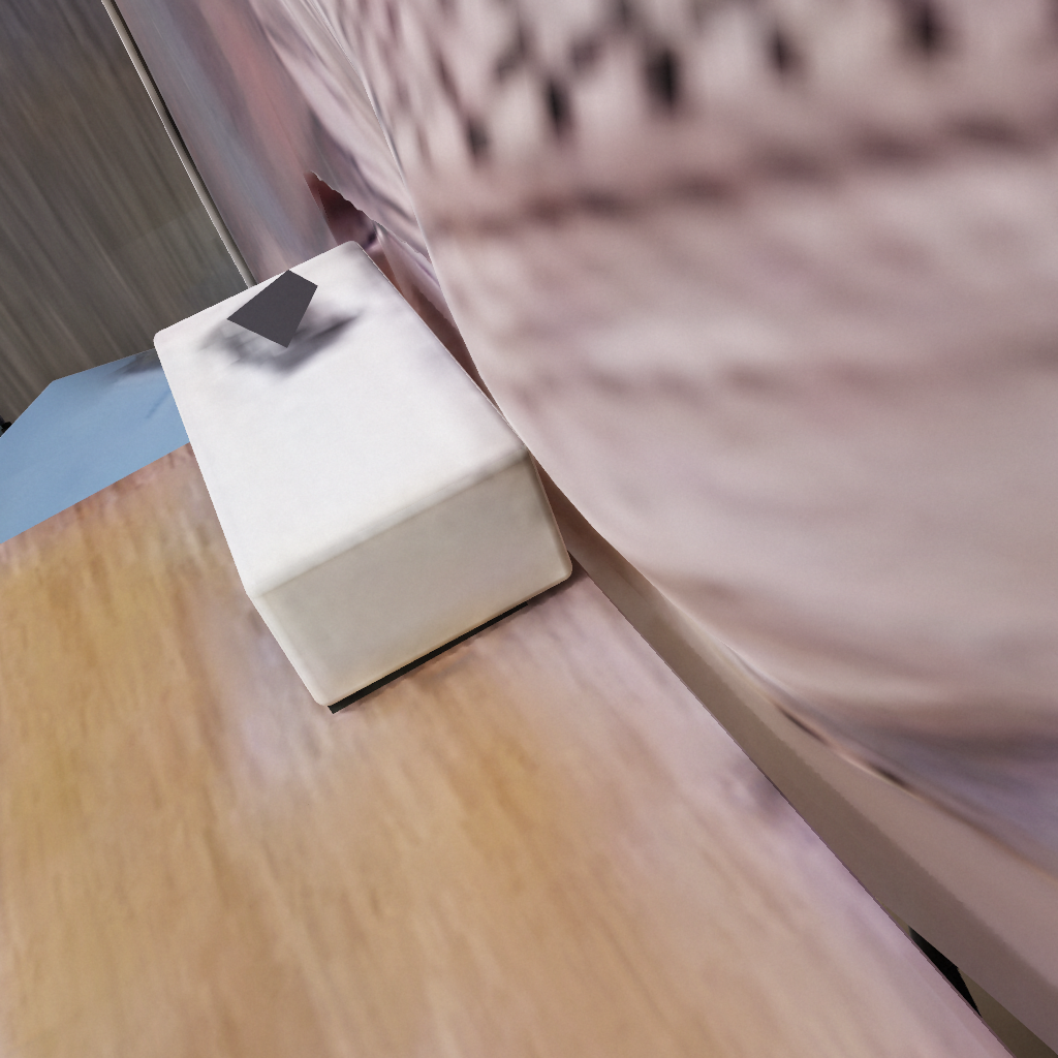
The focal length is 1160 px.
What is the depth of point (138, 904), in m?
0.26
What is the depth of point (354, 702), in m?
0.28
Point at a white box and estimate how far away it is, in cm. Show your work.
Pixel: (407, 492)
Edges: (224, 535), (482, 390)
Apparent size = √((482 - 224)² + (535 - 390)²) = 296 px
True size ≈ 7.0 cm
Depth = focal length × true size / apparent size = 1160 × 7.0 / 296 = 27.4 cm
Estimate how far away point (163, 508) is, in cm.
37.3
